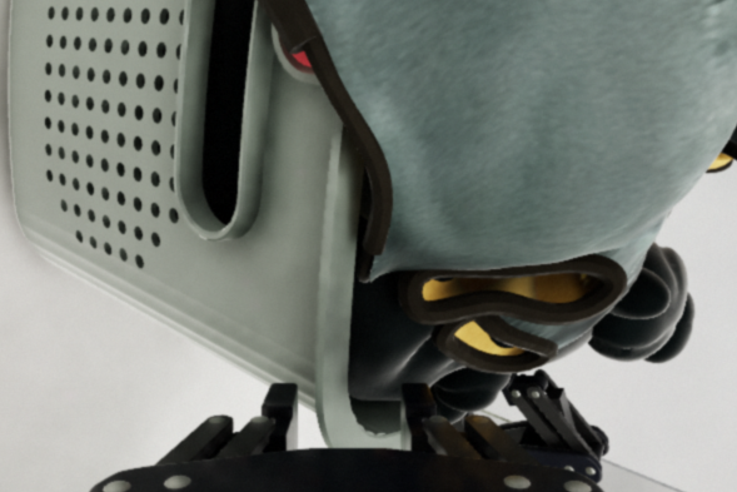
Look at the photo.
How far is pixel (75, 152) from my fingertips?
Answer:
148 mm
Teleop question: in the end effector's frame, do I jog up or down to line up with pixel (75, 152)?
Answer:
up
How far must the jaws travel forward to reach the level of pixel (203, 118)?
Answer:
26 mm
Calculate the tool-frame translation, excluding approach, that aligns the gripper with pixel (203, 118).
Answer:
45 mm to the left / 84 mm up
